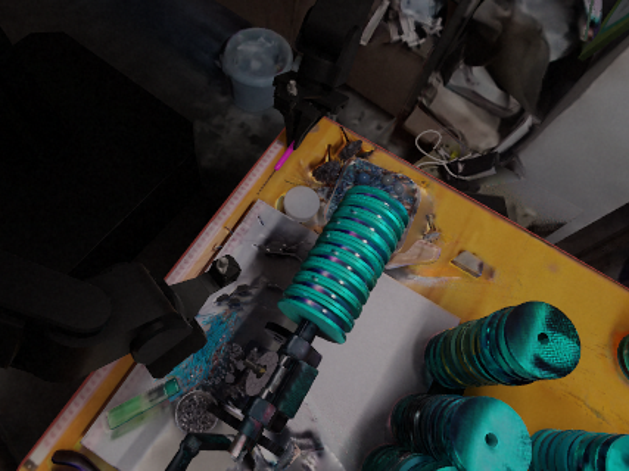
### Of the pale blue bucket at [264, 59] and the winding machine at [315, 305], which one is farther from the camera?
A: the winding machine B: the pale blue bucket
B

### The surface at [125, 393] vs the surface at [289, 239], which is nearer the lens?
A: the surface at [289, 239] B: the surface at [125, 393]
B

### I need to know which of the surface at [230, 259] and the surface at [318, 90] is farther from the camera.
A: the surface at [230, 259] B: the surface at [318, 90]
B

